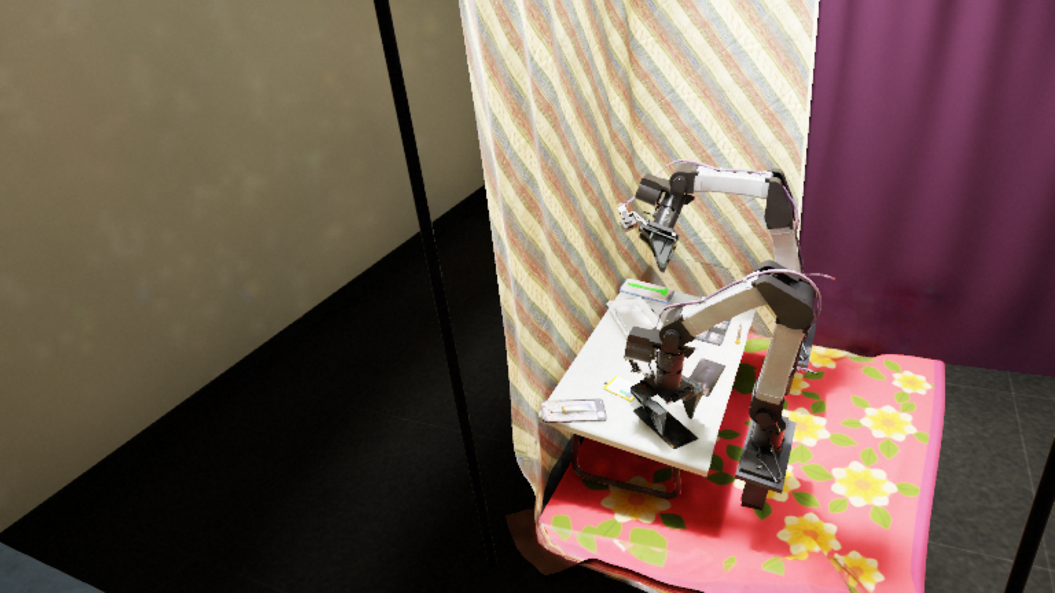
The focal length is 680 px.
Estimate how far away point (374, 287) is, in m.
2.86
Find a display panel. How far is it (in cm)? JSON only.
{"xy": [702, 372], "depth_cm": 175.7}
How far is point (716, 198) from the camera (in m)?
2.08
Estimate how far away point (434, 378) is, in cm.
223.6
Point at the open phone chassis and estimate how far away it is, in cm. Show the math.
Location: (592, 416)
Edges: (541, 410), (605, 410)
Size in the image = 605 - 541 = 64 px
Physical size ≈ 15.4 cm
Distance from the camera = focal length · physical size / size in the image = 680 · 15.4 / 64 = 163.6 cm
